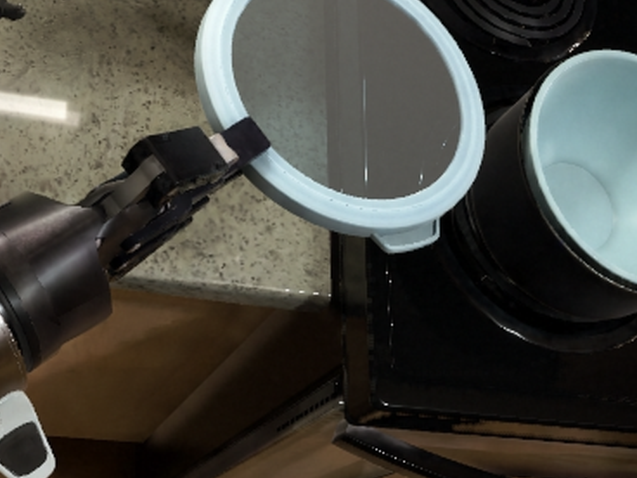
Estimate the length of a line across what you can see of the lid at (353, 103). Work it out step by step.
True size ≈ 18.5 cm
Edges: (206, 11), (474, 180)
Size in the image = √((474 − 206)² + (180 − 11)²) = 317 px
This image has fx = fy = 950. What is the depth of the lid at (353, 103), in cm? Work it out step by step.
Distance = focal length × true size ÷ size in the image = 950 × 18.5 ÷ 317 = 55.4 cm
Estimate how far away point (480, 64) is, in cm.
79.9
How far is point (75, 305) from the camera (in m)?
0.434
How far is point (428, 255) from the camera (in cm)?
72.4
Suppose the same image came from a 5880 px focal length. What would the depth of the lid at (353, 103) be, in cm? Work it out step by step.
Distance = focal length × true size ÷ size in the image = 5880 × 18.5 ÷ 317 = 343.2 cm
